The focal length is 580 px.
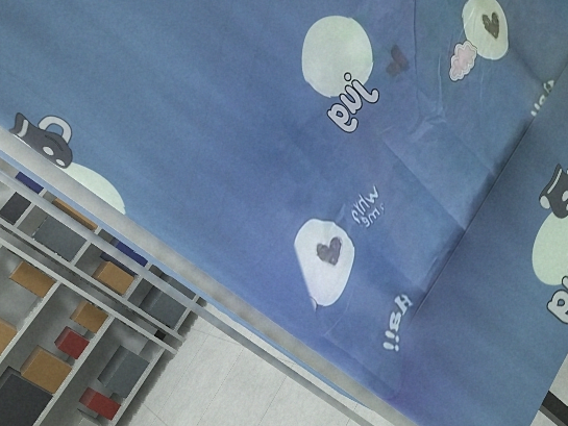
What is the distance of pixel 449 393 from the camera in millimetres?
1144

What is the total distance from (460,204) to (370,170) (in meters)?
0.215

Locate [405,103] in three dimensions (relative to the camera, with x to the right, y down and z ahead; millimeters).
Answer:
(223, -200, 1053)

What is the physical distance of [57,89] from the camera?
0.845 metres

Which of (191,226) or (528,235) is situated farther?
(528,235)

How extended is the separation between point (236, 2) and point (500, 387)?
916mm

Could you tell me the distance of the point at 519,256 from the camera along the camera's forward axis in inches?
47.16

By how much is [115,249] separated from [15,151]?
31.24 inches

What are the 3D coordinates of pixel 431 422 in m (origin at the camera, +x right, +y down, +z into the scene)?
(0.310, 0.439, 1.193)

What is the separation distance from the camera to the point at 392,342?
3.553ft

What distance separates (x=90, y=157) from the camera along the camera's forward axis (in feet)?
2.920

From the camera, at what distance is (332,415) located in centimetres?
229.8

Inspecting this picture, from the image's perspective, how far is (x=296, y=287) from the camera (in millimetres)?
1002

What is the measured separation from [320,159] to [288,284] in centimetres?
22.5

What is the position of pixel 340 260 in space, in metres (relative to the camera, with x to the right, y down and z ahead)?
(0.100, 0.085, 1.020)

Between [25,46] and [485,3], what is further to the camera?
[485,3]

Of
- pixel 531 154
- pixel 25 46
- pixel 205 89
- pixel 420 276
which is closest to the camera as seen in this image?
pixel 25 46

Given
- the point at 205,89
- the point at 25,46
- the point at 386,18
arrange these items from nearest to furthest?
the point at 25,46, the point at 205,89, the point at 386,18

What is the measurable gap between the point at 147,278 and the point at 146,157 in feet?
2.437

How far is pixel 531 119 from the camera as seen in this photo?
1200mm

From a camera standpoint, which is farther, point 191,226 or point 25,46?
point 191,226

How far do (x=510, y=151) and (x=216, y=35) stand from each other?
64.5 cm

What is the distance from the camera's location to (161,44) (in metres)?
0.895
